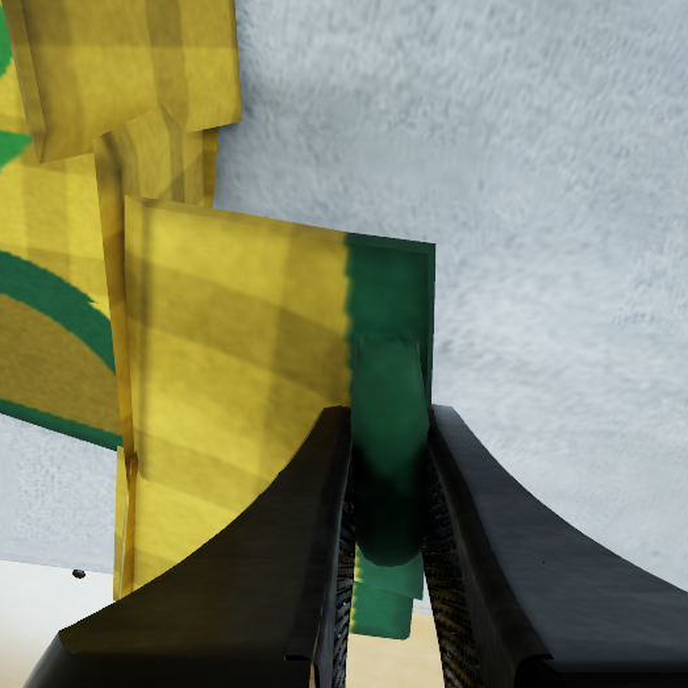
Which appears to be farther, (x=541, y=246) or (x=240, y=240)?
(x=541, y=246)

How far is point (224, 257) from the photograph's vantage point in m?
0.11

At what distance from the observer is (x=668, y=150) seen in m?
0.19

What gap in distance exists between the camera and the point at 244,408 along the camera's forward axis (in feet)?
0.41

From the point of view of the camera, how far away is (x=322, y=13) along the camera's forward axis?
0.18m

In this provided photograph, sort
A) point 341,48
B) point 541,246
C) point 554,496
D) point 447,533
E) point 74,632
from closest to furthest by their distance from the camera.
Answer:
1. point 74,632
2. point 447,533
3. point 341,48
4. point 541,246
5. point 554,496

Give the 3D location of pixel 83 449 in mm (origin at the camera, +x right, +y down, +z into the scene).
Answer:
(-104, 42, 249)

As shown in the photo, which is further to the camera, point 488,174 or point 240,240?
point 488,174

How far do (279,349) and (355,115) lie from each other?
0.345 feet

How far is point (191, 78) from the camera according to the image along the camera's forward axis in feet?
0.52

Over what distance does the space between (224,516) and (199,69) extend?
11.3 cm

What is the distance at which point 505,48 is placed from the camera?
18.2cm

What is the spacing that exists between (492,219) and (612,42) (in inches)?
2.35

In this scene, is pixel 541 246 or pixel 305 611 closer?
pixel 305 611

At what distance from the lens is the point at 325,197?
20.3 cm

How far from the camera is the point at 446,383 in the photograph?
0.23 meters

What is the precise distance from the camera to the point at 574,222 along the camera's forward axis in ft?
0.67

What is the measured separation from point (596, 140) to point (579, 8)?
3.7 cm

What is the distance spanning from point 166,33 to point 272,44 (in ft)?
0.14

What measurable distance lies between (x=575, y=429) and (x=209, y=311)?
0.17 metres

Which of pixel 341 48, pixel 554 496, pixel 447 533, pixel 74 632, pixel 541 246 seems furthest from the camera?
pixel 554 496

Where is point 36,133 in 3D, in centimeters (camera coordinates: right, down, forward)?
(-5.7, -3.9, 11.6)

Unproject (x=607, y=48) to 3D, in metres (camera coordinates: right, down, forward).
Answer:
(0.077, -0.086, 0.181)
